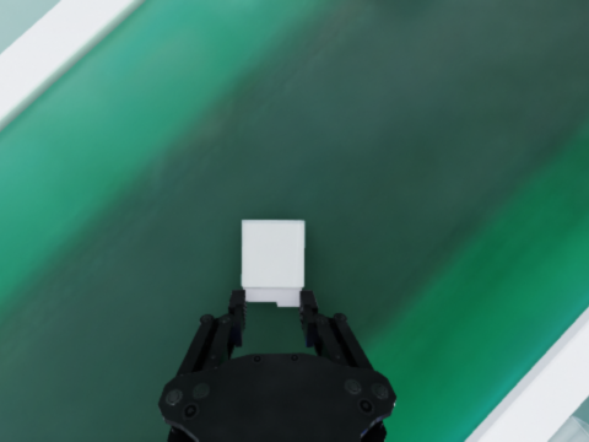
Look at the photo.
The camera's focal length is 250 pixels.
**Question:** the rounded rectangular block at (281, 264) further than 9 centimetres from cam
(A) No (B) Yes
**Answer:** (B) Yes

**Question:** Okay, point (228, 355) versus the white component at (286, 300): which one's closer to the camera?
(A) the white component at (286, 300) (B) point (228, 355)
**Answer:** (B) point (228, 355)

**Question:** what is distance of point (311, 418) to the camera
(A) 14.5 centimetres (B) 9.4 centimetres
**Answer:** (B) 9.4 centimetres

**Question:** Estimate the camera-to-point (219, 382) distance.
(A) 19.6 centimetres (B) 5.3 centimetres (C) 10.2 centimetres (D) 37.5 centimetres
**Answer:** (C) 10.2 centimetres

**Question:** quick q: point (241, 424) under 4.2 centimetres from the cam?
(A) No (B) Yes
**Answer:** (A) No

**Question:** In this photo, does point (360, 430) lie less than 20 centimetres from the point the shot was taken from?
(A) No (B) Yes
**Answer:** (B) Yes

